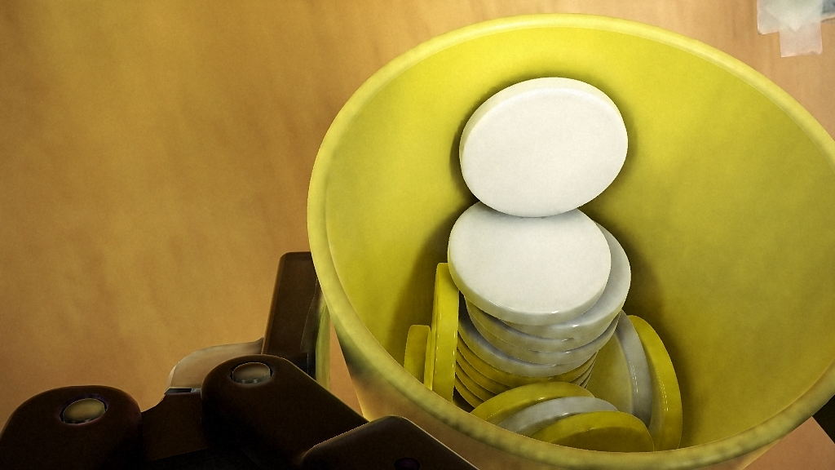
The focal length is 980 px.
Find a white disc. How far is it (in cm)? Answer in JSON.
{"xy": [492, 248], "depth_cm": 17.1}
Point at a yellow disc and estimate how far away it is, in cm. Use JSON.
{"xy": [671, 428], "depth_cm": 17.6}
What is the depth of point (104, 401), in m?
0.110
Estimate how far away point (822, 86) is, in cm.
29.4
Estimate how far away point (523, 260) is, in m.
0.170
